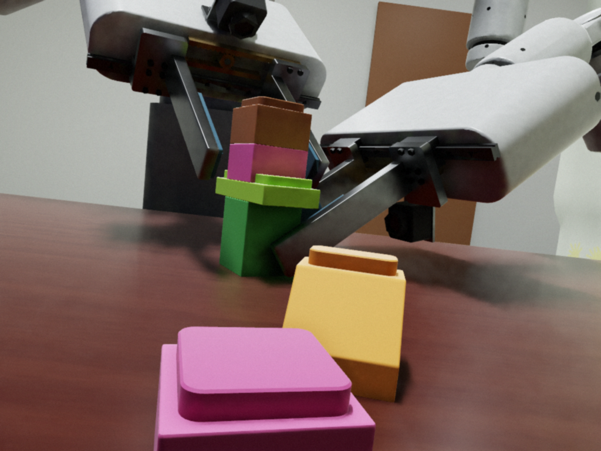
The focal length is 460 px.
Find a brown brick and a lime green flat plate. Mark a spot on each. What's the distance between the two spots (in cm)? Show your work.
Brown brick: pixel (260, 128), depth ~ 22.9 cm
Lime green flat plate: pixel (257, 194), depth ~ 22.2 cm
Difference in the image plane ~ 3.3 cm
Depth difference = 22.9 - 22.2 = 0.7 cm
Total distance = sqrt(difference in the image plane**2 + depth difference**2) = sqrt(3.3**2 + 0.7**2) = 3.4 cm
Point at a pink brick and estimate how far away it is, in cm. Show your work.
Pixel: (272, 160)
Edges: (228, 160), (306, 168)
Size in the image = sqrt((306 - 228)**2 + (168 - 160)**2) = 78 px
Physical size ~ 4.3 cm
Distance = focal length * physical size / size in the image = 460 * 4.3 / 78 = 25.4 cm
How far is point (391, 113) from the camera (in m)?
0.312
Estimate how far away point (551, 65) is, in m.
0.258
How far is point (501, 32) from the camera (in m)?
0.620
